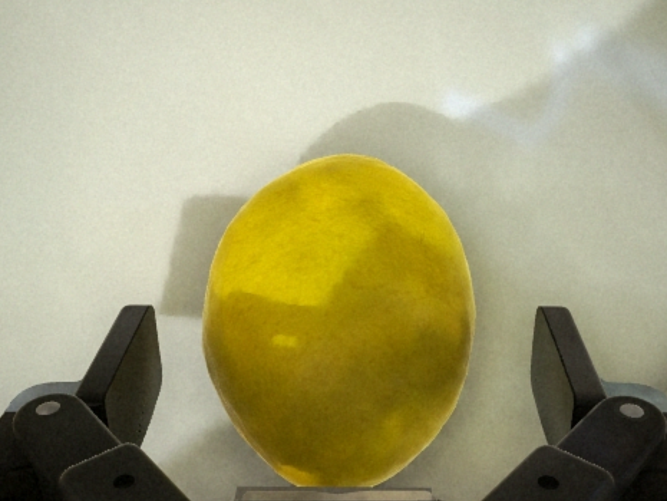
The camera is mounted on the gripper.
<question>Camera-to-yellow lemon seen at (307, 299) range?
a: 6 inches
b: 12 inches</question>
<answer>a</answer>
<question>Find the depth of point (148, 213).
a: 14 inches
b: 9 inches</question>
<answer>b</answer>
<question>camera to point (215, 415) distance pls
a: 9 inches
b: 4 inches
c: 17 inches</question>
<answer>a</answer>
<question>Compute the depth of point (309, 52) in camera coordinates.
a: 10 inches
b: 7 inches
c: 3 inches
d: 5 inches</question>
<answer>a</answer>
